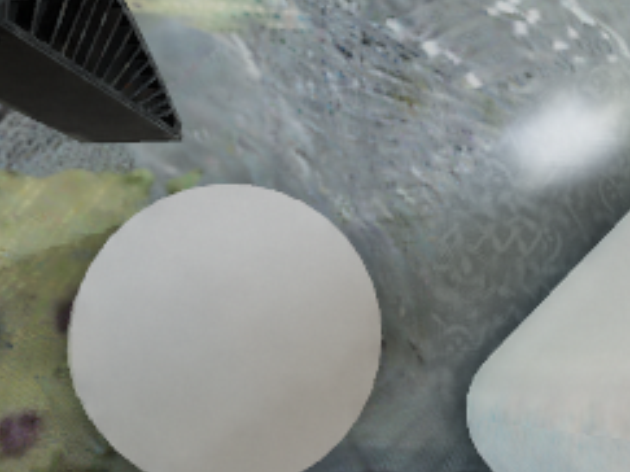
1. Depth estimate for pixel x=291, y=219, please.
About 239 mm
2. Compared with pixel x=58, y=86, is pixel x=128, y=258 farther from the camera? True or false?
True
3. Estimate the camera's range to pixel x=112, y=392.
About 213 mm
